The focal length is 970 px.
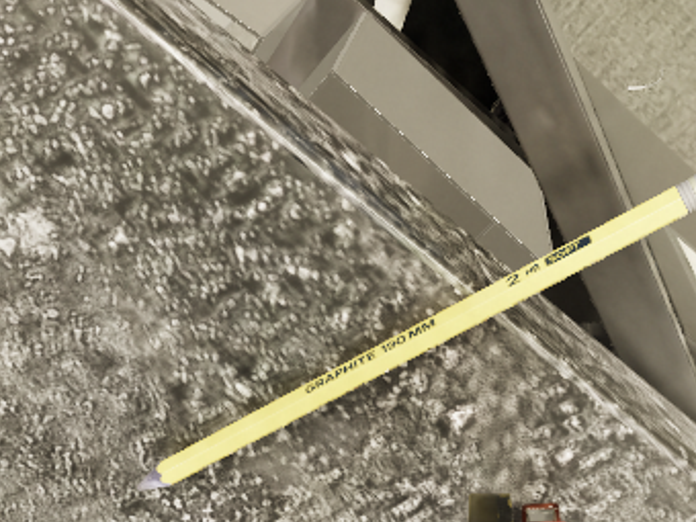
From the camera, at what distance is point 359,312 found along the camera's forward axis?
25.1 centimetres

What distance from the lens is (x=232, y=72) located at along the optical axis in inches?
9.52

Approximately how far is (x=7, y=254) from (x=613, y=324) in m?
0.169

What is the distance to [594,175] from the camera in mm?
270

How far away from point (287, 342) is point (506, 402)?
2.38 inches

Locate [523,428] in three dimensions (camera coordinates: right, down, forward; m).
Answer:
(0.048, 0.046, 0.259)

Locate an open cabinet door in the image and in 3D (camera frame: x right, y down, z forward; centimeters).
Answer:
[566,177], at (6.1, -2.3, 27.1)

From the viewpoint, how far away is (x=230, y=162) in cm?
23.9

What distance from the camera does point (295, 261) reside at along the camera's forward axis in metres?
0.247

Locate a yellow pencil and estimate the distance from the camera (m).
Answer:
(572, 261), 0.231 m

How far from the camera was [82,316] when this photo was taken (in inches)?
10.26

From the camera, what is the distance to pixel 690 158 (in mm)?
1095

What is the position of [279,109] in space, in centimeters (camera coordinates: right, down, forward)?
(-1.6, -3.6, 24.5)

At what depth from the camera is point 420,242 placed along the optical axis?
244mm

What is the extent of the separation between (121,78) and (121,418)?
9.3 cm

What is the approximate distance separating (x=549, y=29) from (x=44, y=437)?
0.177 metres
